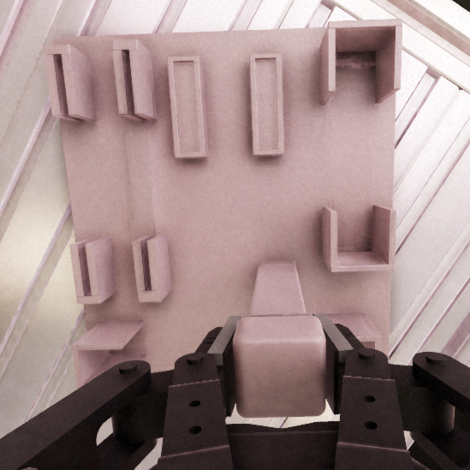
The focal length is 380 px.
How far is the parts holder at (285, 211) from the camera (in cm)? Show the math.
Physical size ≈ 20.5 cm
Edges: (74, 233), (396, 214)
Apparent size = √((396 - 74)² + (233 - 214)²) = 323 px
Depth = focal length · physical size / apparent size = 380 · 20.5 / 323 = 24.1 cm
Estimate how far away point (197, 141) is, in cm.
22.8
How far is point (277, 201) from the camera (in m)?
0.245
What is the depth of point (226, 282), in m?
0.256
